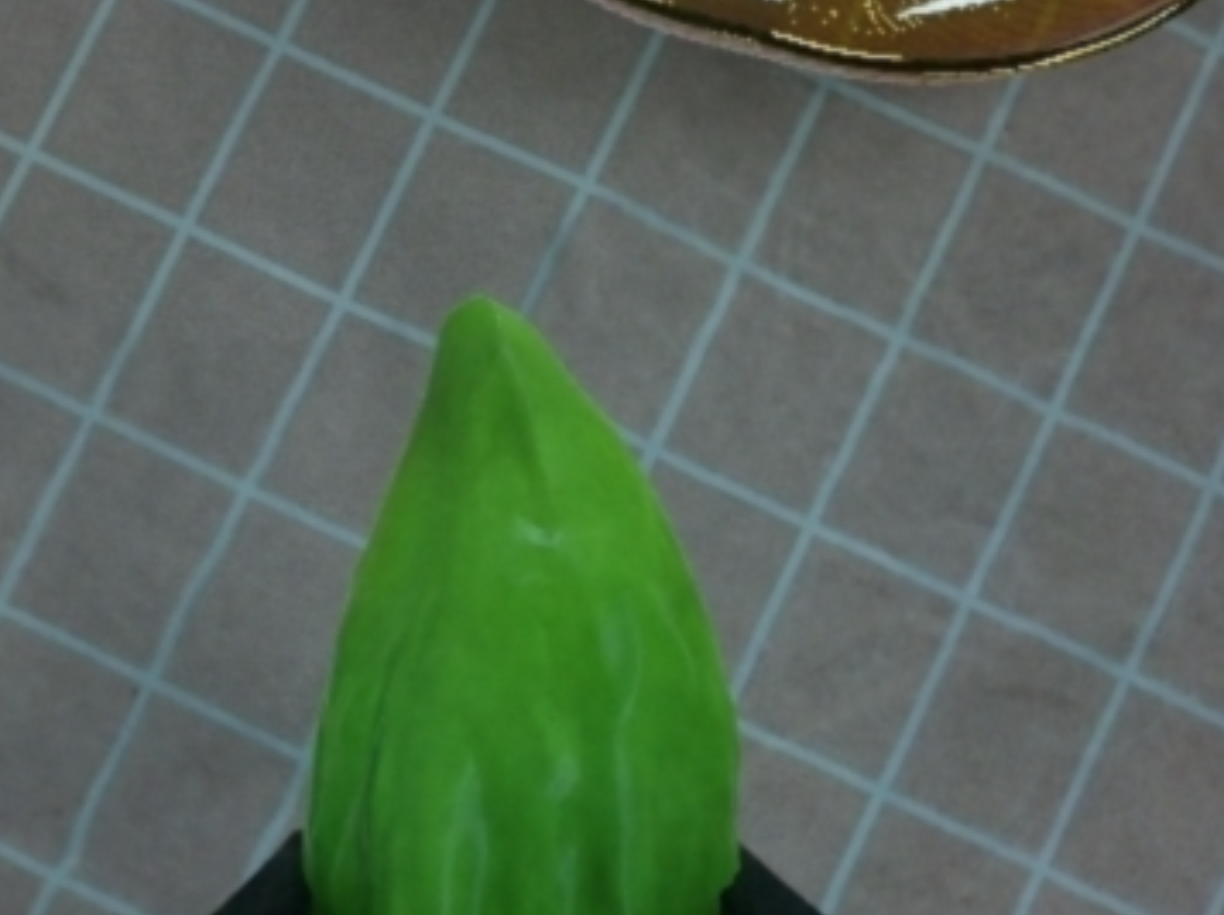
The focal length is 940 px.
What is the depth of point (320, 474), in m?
0.210
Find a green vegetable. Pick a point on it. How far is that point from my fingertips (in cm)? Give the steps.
Where the fingertips would meet: at (512, 894), depth ≈ 11.6 cm
Green vegetable: at (533, 567), depth ≈ 8.8 cm
Forward = object depth - fingertip depth = 8.8 - 11.6 = -2.8 cm
Right of the fingertips ≈ 0.1 cm
Down from the fingertips ≈ -4.1 cm
Total distance = sqrt(forward^2 + right^2 + down^2) = sqrt((-2.8)^2 + 0.1^2 + (-4.1)^2) = 5.0 cm
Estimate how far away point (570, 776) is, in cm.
8.3
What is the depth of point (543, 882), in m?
0.082
